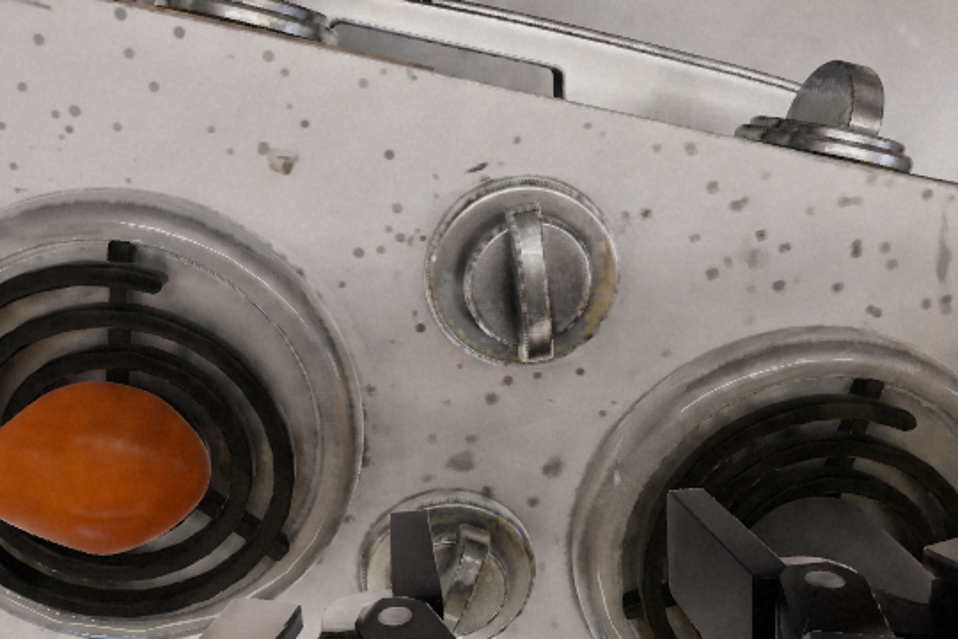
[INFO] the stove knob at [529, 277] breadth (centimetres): 3.4
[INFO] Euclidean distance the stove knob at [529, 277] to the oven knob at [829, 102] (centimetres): 13.3
